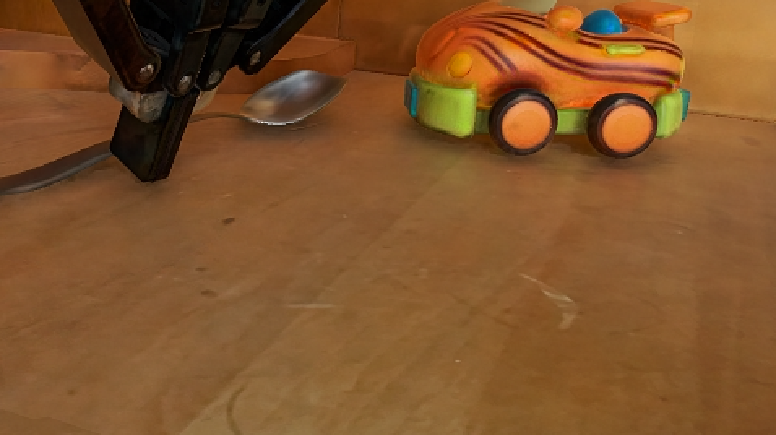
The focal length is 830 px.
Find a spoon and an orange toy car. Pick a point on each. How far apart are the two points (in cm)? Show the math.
Spoon: at (314, 91), depth ~ 40.7 cm
Orange toy car: at (468, 73), depth ~ 35.2 cm
Gap in the image plane ~ 6.2 cm
Depth gap = 40.7 - 35.2 = 5.5 cm
Total distance = sqrt(gap in the image plane**2 + depth gap**2) = sqrt(6.2**2 + 5.5**2) = 8.3 cm
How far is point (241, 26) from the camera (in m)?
0.259
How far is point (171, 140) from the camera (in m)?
0.280
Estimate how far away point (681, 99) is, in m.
0.363
